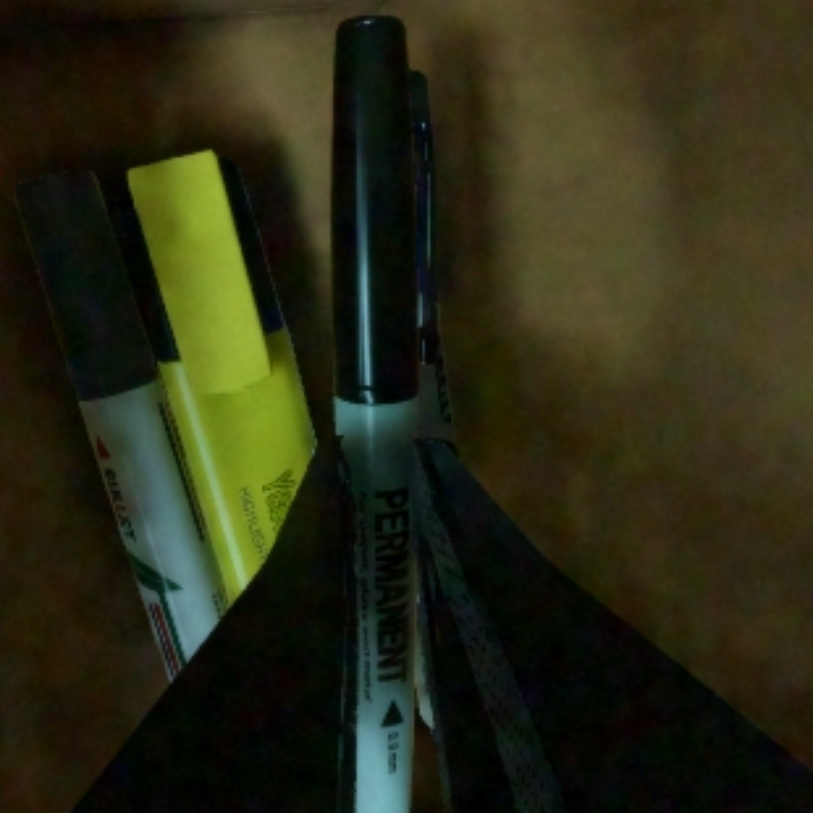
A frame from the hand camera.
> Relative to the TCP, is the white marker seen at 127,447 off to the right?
No
